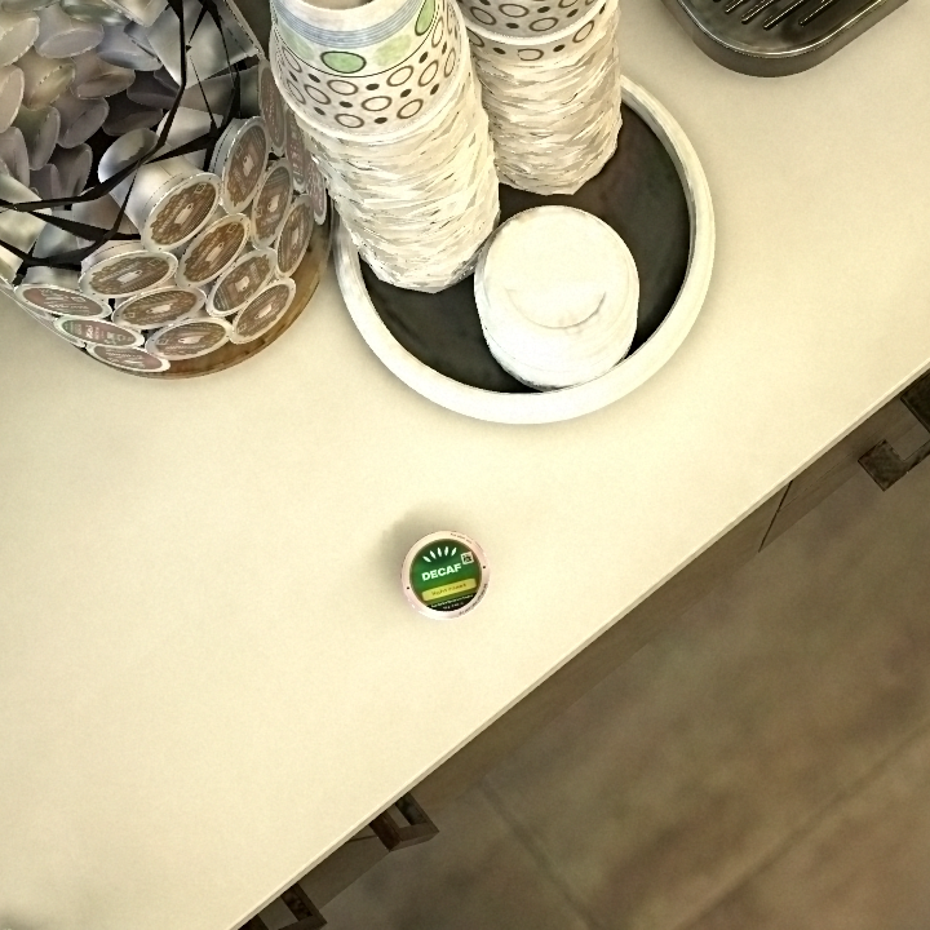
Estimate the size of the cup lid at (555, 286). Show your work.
Real span ≈ 9.3 cm
Opposite edges: (474, 286), (639, 286)
Span in pixels = 639 - 474 = 165 px
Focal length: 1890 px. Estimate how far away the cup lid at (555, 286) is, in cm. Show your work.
Depth = focal length · real span / span in pixels = 1890 · 9.3 / 165 = 106.5 cm
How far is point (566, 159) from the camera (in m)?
1.068
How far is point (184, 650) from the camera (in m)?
1.128
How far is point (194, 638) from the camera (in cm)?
112.8
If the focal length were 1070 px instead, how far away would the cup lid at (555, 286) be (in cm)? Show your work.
Depth = focal length · real span / span in pixels = 1070 · 9.3 / 165 = 60.3 cm
